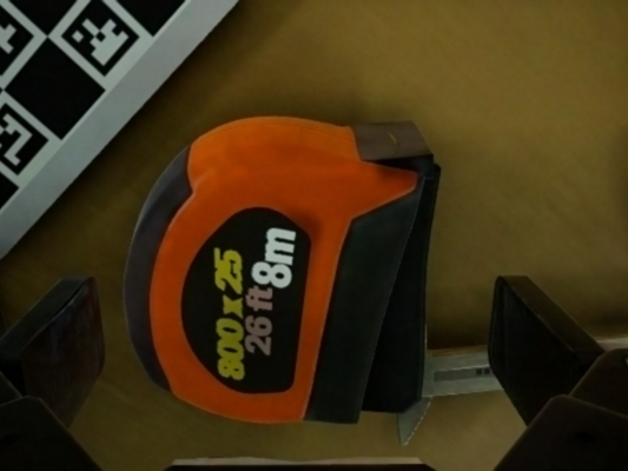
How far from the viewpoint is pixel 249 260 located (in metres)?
0.14

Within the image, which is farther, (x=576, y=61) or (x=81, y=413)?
(x=81, y=413)

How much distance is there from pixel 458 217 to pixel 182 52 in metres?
0.10

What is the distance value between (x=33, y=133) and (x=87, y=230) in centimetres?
3.4

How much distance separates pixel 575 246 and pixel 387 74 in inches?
3.30

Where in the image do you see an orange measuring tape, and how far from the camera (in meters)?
[232, 282], 0.145 meters

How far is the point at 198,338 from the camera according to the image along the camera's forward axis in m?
0.15

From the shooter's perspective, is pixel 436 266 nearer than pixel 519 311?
No

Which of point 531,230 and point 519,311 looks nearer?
point 519,311

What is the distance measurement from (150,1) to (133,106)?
0.093 feet

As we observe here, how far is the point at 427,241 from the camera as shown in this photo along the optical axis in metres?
0.15

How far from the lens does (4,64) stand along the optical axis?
0.531ft

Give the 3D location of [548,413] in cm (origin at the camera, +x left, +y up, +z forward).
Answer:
(-2.6, -2.0, 6.9)

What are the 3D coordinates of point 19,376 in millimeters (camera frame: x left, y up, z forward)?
(47, -22, 94)

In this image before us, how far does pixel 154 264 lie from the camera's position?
144 mm

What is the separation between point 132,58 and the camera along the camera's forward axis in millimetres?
163

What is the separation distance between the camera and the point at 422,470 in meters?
0.07

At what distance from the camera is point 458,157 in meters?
0.18
